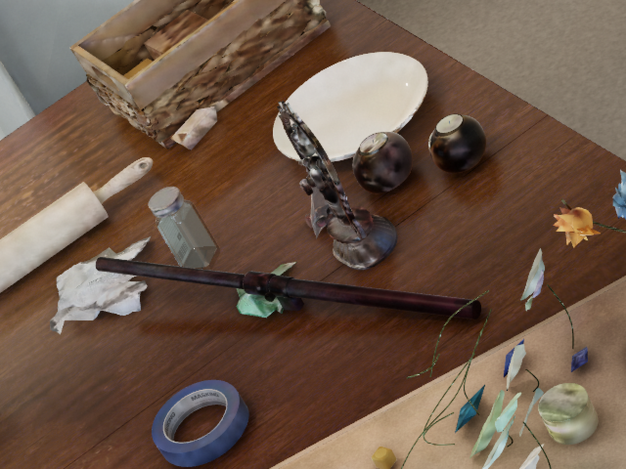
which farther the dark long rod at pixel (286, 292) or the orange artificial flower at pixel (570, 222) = the dark long rod
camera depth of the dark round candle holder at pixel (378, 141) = 213 centimetres
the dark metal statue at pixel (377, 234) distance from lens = 206 centimetres
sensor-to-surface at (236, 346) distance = 205 centimetres
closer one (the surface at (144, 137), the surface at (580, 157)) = the surface at (580, 157)
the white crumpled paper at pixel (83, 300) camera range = 219 centimetres
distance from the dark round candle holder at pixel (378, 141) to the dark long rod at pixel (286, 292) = 24 centimetres
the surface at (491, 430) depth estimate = 175 centimetres
